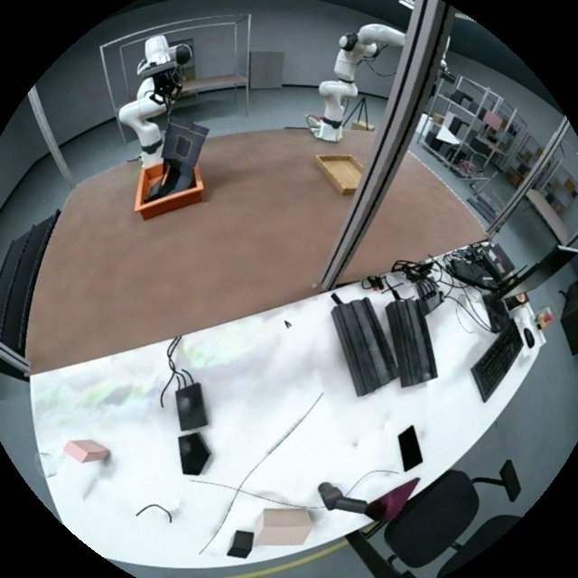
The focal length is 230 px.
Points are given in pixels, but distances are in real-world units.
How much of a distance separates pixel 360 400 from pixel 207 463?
0.423 metres

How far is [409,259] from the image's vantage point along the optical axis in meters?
0.756

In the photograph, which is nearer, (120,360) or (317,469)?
(317,469)

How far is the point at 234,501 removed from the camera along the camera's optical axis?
36.1 cm

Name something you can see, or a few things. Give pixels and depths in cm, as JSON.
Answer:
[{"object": "keyboard", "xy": [511, 339], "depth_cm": 59.9}, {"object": "adapter", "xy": [185, 405], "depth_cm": 45.4}, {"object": "small carton", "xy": [270, 523], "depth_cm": 28.6}, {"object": "tub", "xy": [176, 200], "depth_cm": 74.7}, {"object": "power supply", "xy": [403, 334], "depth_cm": 56.2}]

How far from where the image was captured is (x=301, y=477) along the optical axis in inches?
16.15

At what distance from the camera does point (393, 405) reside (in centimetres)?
51.1

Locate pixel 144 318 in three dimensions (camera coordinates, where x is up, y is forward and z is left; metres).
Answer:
(-0.086, 0.563, 0.426)

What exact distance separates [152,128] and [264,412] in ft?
4.150

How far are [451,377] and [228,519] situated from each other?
0.759m

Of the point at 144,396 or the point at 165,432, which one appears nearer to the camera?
the point at 165,432

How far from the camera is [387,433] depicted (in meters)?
0.473

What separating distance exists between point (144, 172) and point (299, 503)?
1362mm

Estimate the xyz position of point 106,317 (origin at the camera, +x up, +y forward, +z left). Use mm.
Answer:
(-90, 546, 581)

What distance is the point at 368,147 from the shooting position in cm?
122.2

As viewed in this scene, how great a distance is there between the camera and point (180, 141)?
0.621 meters

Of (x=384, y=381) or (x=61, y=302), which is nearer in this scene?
(x=384, y=381)

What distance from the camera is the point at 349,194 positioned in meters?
0.902
